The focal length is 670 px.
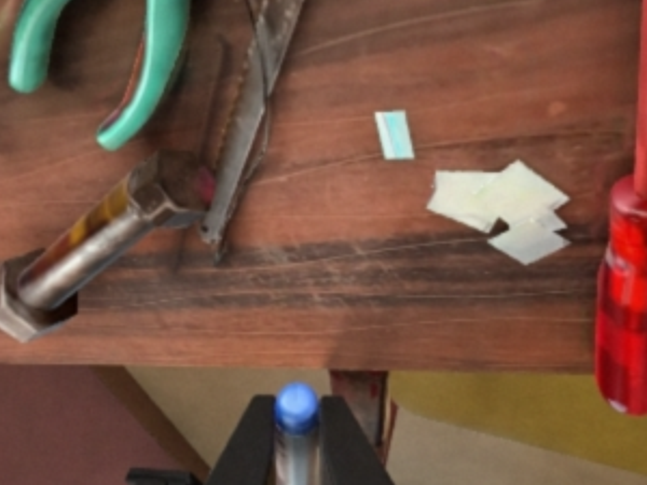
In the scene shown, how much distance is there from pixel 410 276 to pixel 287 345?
3.46 inches

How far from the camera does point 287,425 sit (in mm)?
115

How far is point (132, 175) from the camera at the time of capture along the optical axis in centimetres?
24.2

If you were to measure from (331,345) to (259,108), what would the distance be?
0.136 metres

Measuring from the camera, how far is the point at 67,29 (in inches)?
8.74

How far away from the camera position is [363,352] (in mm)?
316

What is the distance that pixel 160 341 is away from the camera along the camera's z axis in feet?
1.183

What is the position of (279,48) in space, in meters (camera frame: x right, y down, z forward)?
(-0.014, -0.061, 0.204)

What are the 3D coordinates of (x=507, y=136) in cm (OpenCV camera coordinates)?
(5.7, -3.4, 20.9)

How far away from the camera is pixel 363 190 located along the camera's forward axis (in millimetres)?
242

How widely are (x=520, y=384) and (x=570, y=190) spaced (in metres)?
0.595

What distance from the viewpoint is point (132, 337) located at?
1.200 ft

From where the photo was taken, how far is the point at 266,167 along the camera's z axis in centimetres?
24.6

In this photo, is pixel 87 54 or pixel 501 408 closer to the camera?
pixel 87 54

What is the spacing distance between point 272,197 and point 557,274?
0.108 m
